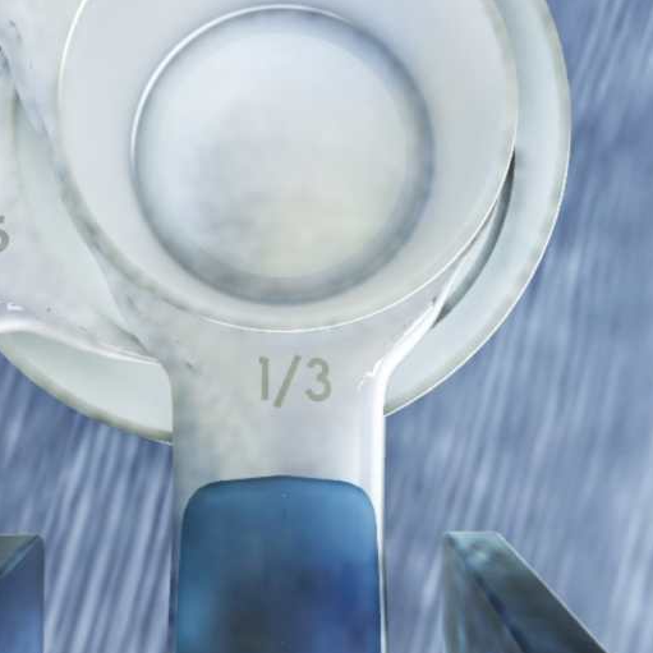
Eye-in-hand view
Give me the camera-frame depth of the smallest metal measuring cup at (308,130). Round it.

9 cm

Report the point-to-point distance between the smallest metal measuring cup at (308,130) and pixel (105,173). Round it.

4 cm

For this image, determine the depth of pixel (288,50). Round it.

9 cm

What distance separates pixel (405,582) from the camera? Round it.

11 cm

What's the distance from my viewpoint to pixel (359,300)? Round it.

7 cm

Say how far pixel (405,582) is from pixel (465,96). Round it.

10 cm

